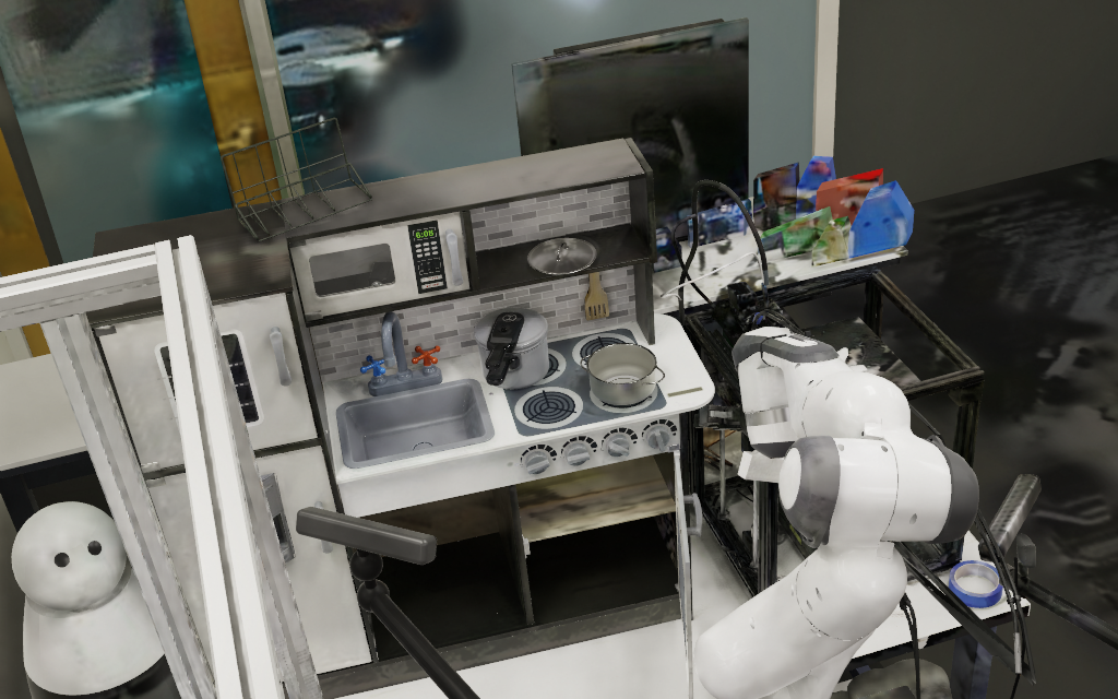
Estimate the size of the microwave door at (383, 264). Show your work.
True size ~ 27.3 cm
Endpoints: (298, 282), (463, 249)
Size in the image = sqrt((463 - 298)**2 + (282 - 249)**2) = 168 px
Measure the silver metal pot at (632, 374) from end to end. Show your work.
True size ~ 12.5 cm
Endpoints: (590, 389), (655, 357)
Size in the image = sqrt((655 - 590)**2 + (389 - 357)**2) = 72 px
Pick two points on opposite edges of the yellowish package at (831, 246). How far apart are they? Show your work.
True size ~ 8.6 cm
Endpoints: (830, 263), (833, 219)
Size in the image = sqrt((833 - 830)**2 + (263 - 219)**2) = 44 px
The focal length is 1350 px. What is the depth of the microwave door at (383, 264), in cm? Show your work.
Depth = focal length * true size / size in the image = 1350 * 27.3 / 168 = 219.4 cm
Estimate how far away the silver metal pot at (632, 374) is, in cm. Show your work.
Depth = focal length * true size / size in the image = 1350 * 12.5 / 72 = 234.4 cm
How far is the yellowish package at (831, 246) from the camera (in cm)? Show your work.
Depth = focal length * true size / size in the image = 1350 * 8.6 / 44 = 263.9 cm
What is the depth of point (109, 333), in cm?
197.6
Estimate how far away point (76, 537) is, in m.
2.194
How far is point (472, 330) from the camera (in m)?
2.446
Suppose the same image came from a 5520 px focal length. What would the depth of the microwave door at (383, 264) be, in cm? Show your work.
Depth = focal length * true size / size in the image = 5520 * 27.3 / 168 = 897.0 cm
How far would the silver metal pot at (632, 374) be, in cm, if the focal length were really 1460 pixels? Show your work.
Depth = focal length * true size / size in the image = 1460 * 12.5 / 72 = 253.5 cm
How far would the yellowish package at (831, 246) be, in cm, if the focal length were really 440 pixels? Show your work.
Depth = focal length * true size / size in the image = 440 * 8.6 / 44 = 86.0 cm
